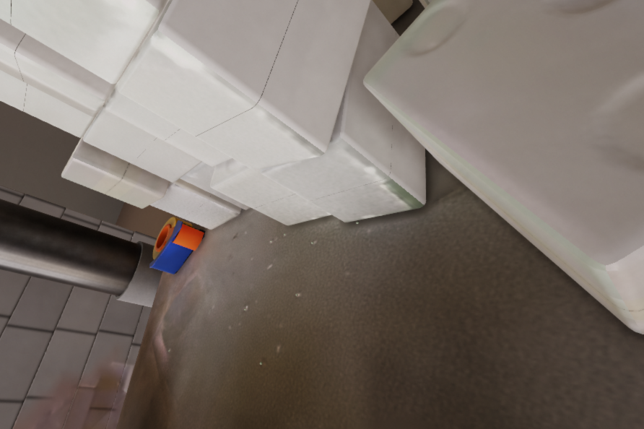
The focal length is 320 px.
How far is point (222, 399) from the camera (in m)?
0.47
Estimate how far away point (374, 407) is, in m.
0.31
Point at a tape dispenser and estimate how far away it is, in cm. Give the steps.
Position in the image: (177, 241)
Opposite edges: (163, 271), (188, 222)
Size in the image = √((188 - 163)² + (271 - 222)²) = 55 px
True size ≈ 13.1 cm
Distance = focal length · true size / size in the image = 320 · 13.1 / 55 = 76.2 cm
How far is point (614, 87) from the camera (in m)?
0.14
